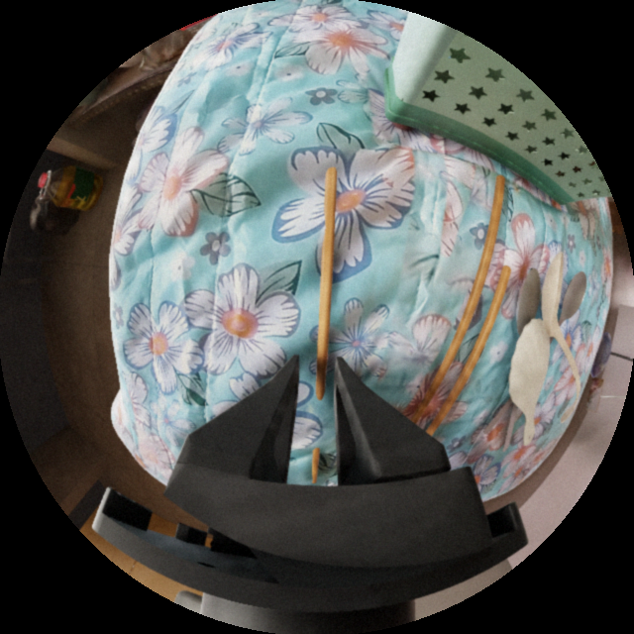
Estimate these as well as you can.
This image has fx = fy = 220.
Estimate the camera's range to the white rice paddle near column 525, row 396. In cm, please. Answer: 11.2
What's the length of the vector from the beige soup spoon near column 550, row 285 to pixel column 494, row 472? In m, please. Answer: 0.222
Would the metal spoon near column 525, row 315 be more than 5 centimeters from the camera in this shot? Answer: yes
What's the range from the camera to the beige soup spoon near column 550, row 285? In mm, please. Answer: 88
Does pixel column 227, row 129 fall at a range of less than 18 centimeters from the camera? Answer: yes
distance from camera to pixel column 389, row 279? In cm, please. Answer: 11.6
